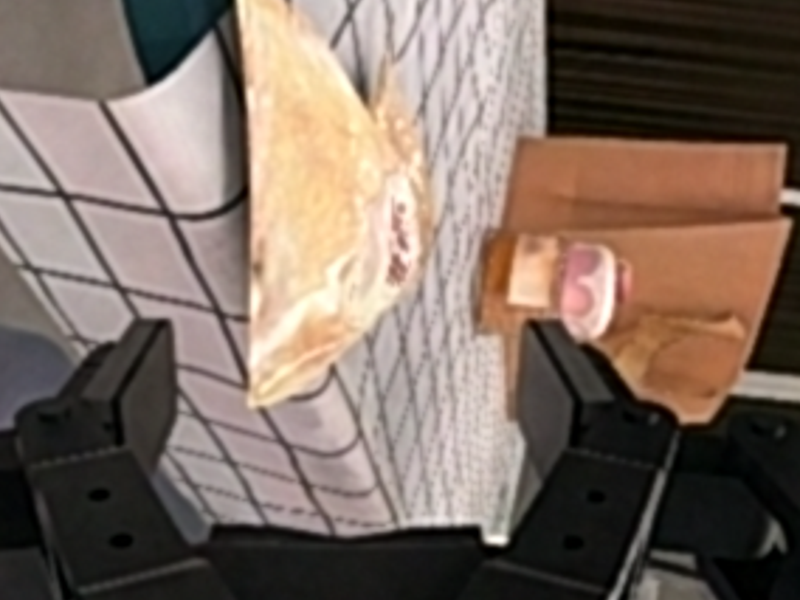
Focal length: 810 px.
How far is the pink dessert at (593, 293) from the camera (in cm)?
61.0
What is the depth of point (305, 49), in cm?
20.6
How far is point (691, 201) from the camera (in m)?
0.700
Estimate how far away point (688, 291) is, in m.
0.717
